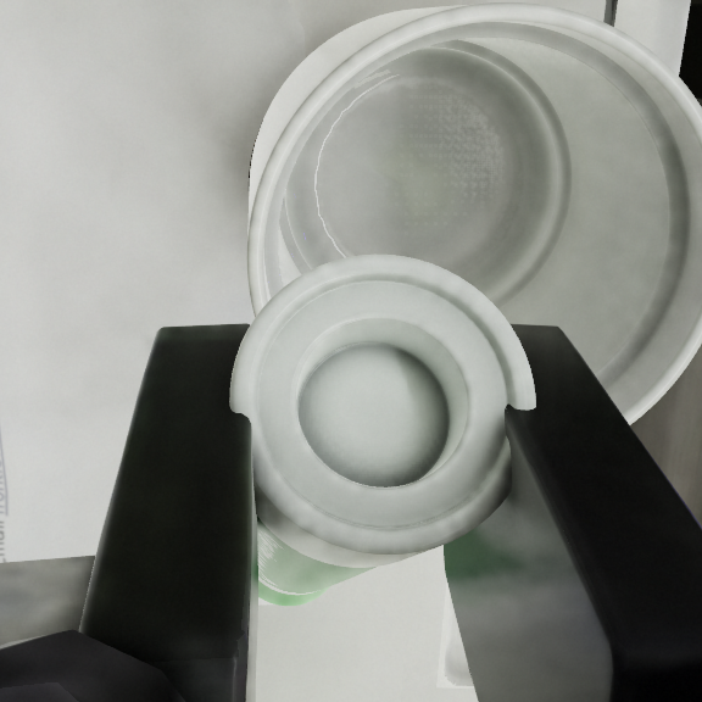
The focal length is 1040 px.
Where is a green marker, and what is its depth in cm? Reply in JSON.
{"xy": [391, 375], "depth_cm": 6.8}
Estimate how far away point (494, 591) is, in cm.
6.5
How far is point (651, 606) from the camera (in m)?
0.045
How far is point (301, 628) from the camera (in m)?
0.344
